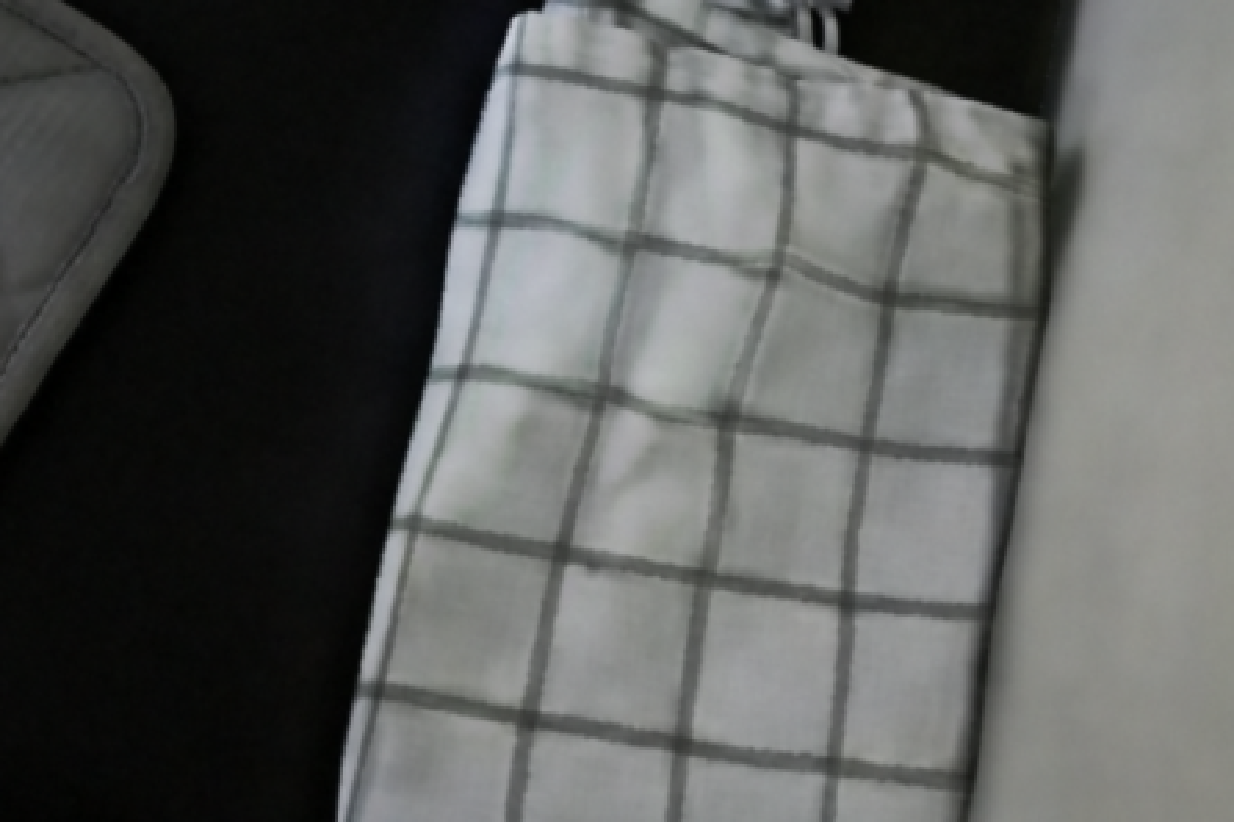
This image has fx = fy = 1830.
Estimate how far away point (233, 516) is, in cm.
44.8
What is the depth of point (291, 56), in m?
0.480
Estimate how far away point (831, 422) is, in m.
0.457
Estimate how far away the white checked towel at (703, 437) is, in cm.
45.4
